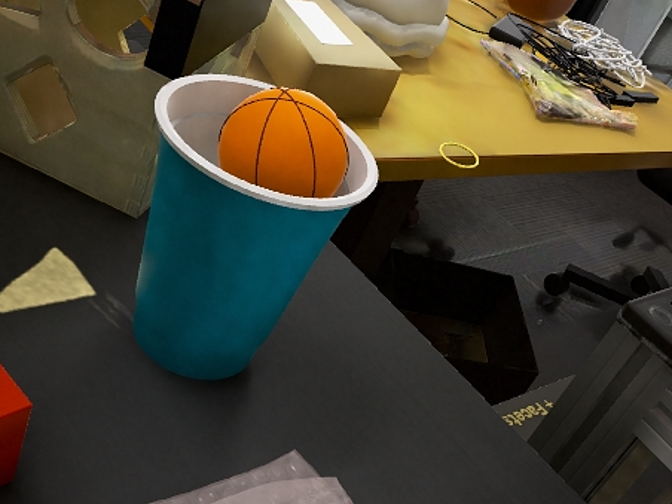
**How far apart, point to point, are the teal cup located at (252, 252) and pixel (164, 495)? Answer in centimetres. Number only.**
10.7

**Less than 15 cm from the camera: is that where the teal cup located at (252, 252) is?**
No.

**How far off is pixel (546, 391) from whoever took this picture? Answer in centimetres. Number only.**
63.8

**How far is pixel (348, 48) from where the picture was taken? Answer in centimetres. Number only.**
64.9

